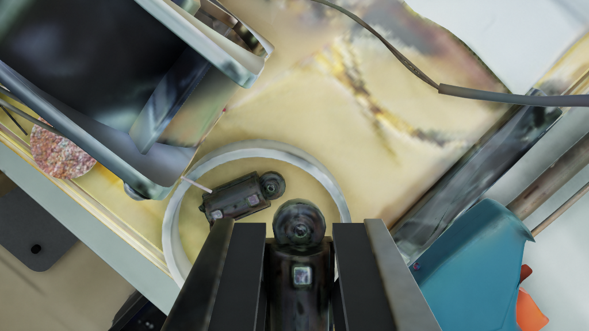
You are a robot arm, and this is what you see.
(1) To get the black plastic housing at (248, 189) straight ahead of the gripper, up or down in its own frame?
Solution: Move the gripper down.
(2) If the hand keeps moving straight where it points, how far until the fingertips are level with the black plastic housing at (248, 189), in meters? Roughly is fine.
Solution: About 0.11 m along the axis.
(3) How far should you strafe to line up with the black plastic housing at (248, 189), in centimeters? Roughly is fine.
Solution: It comes to 2 cm left.
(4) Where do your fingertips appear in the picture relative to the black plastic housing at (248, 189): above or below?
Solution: The fingertips appear below the black plastic housing at (248, 189) in the picture.
